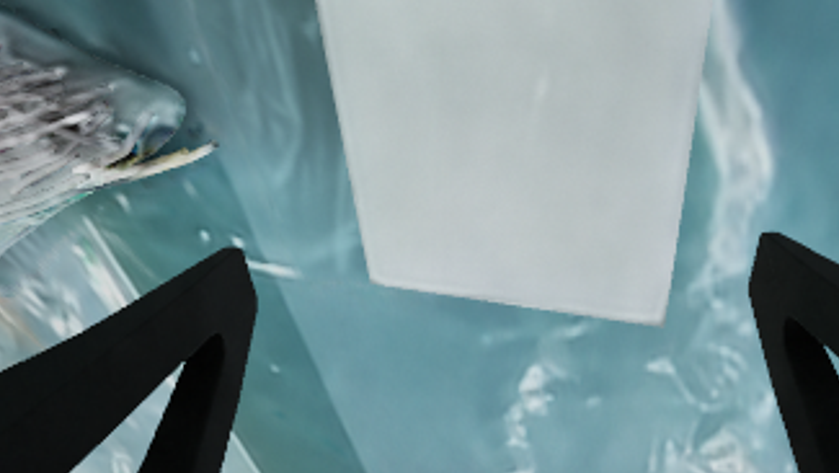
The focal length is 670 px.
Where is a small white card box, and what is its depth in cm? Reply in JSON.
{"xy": [564, 68], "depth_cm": 14.2}
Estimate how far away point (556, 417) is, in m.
0.297
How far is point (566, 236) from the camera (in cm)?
16.7
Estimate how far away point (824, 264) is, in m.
0.098
